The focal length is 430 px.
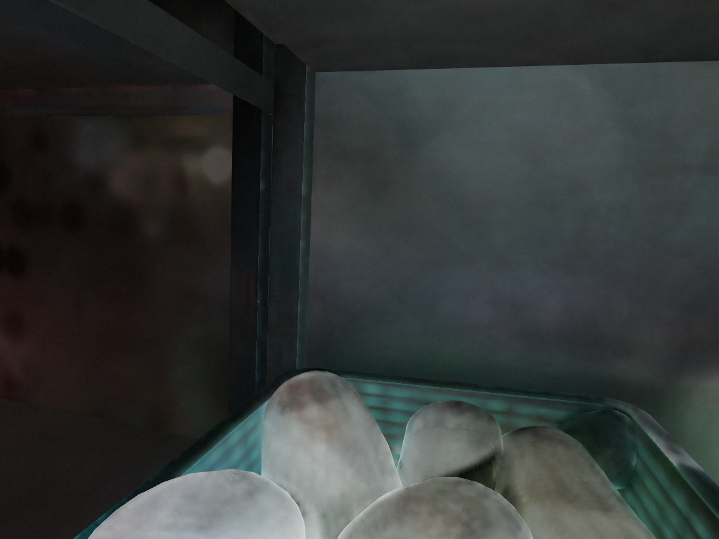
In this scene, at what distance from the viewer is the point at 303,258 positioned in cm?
50.2

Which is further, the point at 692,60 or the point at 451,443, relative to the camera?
the point at 692,60

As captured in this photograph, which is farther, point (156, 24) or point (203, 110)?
point (203, 110)

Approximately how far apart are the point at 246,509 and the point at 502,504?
0.355 feet

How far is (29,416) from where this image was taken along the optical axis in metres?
0.61

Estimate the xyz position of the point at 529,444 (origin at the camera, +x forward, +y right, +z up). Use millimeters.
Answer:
(333, 133, -136)

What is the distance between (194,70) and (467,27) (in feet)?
0.75

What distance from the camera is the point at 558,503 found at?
0.26 metres

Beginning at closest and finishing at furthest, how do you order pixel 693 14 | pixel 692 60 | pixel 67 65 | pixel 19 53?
pixel 693 14 → pixel 692 60 → pixel 19 53 → pixel 67 65

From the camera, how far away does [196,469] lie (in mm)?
288

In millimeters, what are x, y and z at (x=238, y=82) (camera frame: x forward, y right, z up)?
(422, -116, 180)

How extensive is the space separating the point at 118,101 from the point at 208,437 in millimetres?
449

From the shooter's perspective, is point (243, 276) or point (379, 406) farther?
point (243, 276)

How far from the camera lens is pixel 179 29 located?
34.1 centimetres

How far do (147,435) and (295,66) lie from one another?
0.49 metres

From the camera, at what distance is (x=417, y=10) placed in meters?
0.34

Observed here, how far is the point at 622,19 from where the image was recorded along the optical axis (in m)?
0.33

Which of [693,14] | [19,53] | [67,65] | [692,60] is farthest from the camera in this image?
[67,65]

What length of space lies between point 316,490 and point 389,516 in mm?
92

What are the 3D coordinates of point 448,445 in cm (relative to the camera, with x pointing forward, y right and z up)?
(32.6, 6.8, -13.3)

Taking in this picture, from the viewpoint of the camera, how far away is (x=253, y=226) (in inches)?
19.54

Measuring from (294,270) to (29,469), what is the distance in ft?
1.19

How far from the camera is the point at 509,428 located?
0.41 meters
